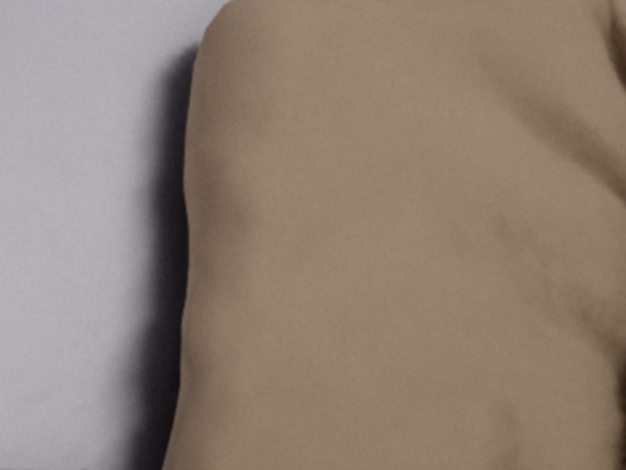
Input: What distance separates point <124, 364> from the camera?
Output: ~132 millimeters
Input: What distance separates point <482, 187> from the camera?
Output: ~164 millimeters
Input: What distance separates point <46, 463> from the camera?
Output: ~119 millimeters
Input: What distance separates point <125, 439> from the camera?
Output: ~128 millimeters
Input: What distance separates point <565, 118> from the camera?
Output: ~188 millimeters
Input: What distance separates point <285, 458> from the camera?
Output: ~118 millimeters
